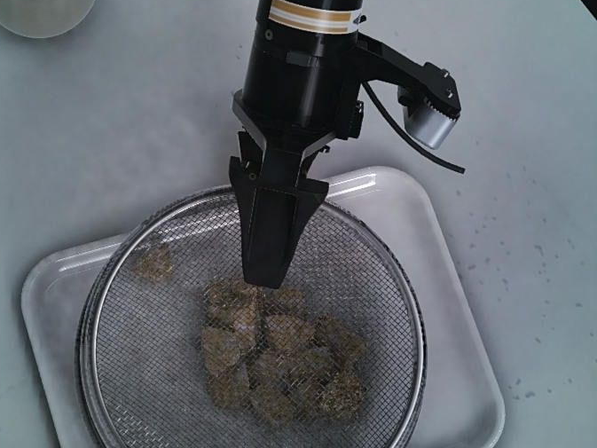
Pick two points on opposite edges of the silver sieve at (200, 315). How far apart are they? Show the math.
Physical span ≈ 19.5 cm
Opposite edges: (80, 315), (422, 315)
Span in pixels = 422 - 80 = 342 px
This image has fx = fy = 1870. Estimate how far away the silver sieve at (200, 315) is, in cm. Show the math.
Depth = focal length × physical span / span in pixels = 1870 × 19.5 / 342 = 106.6 cm
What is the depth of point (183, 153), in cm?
117.7
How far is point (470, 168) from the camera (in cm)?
118.8
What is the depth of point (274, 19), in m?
1.025
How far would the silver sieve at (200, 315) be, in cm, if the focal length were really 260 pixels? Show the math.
Depth = focal length × physical span / span in pixels = 260 × 19.5 / 342 = 14.8 cm
